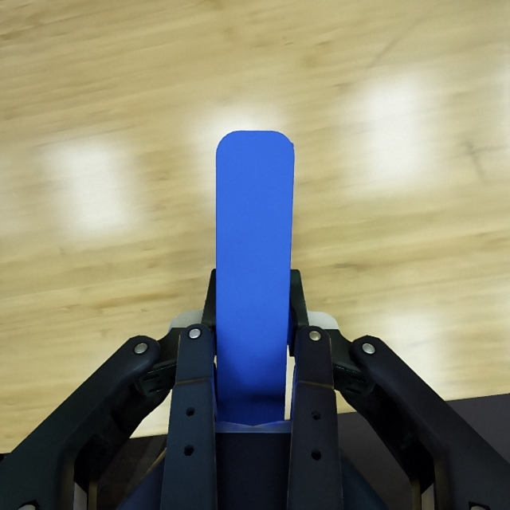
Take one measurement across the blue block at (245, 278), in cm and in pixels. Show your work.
Actual size ≈ 2.8 cm
Opposite edges: (216, 278), (289, 278)
Apparent size = 289 - 216 = 73 px
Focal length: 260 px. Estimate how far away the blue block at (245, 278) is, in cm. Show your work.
Distance = focal length * actual size / apparent size = 260 * 2.8 / 73 = 10.0 cm
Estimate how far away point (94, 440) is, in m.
0.085
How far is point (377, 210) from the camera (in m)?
0.214
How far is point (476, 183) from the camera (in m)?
0.208
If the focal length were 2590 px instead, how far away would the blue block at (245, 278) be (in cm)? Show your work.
Distance = focal length * actual size / apparent size = 2590 * 2.8 / 73 = 99.3 cm
